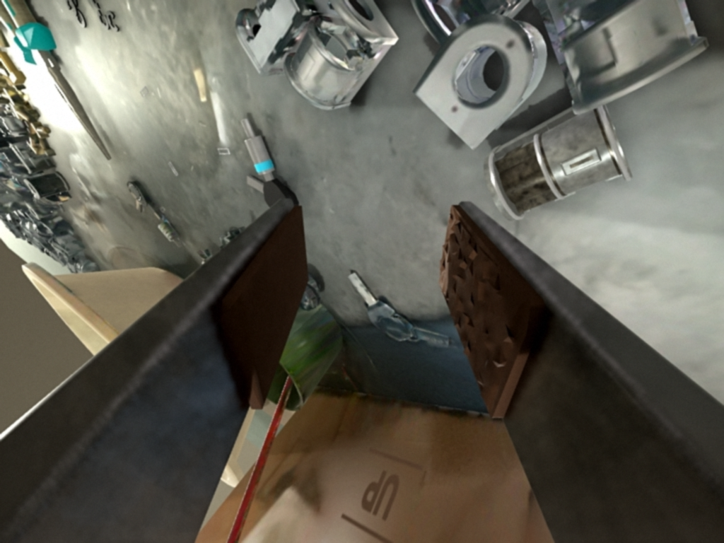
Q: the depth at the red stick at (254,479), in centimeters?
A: around 18.1 cm
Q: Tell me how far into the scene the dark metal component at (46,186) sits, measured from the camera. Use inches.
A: around 16.6 in
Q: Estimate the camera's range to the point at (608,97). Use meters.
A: around 0.081 m
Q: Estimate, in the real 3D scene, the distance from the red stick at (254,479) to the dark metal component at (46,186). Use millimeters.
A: around 515 mm
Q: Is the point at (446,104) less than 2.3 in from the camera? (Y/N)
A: N
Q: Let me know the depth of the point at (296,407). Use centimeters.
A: around 24.2 cm
